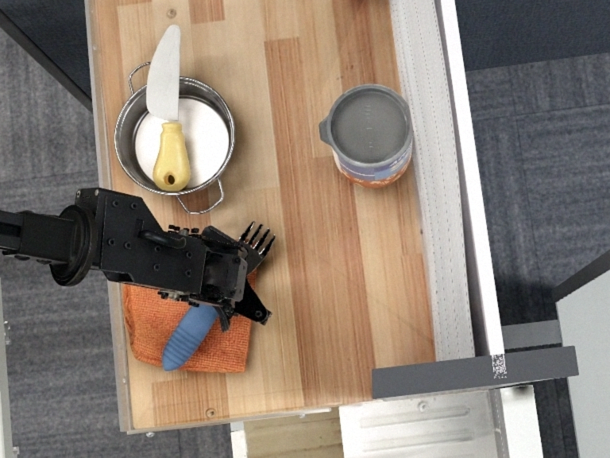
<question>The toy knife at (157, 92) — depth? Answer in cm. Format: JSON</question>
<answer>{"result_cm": 88.5}</answer>
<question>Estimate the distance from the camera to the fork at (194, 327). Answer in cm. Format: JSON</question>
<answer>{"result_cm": 85.9}</answer>
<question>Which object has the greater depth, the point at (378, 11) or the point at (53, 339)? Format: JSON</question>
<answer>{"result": "point at (53, 339)"}</answer>
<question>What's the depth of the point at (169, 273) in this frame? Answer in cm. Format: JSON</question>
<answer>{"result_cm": 68.4}</answer>
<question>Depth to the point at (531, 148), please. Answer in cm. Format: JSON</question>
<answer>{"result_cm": 149.2}</answer>
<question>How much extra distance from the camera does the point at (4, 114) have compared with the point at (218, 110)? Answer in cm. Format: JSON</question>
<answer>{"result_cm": 65.1}</answer>
